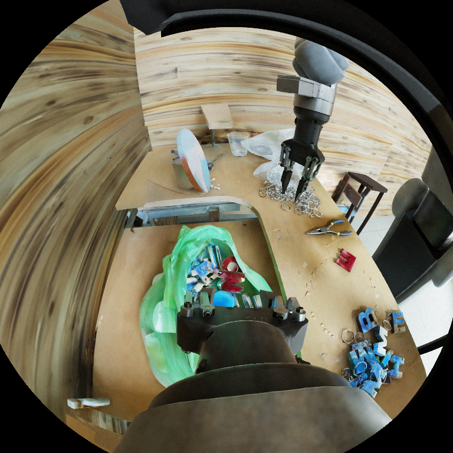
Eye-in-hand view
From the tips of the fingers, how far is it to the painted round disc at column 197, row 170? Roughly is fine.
11in

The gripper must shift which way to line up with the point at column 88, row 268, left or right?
Left

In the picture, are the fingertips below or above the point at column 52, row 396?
Above

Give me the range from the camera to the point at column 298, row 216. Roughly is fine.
15in

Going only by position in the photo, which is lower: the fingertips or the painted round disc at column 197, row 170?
The fingertips

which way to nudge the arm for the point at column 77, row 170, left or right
Left

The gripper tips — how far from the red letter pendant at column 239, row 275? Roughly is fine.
3in

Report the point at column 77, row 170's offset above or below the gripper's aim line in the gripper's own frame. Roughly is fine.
9in up

